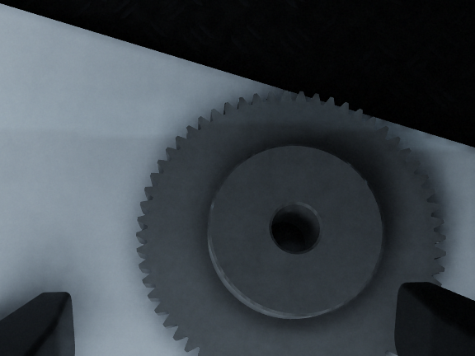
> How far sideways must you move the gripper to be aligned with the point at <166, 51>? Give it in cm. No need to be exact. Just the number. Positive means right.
-1
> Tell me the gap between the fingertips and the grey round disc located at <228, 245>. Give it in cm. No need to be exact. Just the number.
3
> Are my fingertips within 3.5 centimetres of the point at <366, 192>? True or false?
False.
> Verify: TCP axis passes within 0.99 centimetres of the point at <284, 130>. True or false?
False.
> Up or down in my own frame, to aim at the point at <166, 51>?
up
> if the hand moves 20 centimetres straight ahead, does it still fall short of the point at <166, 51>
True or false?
False.
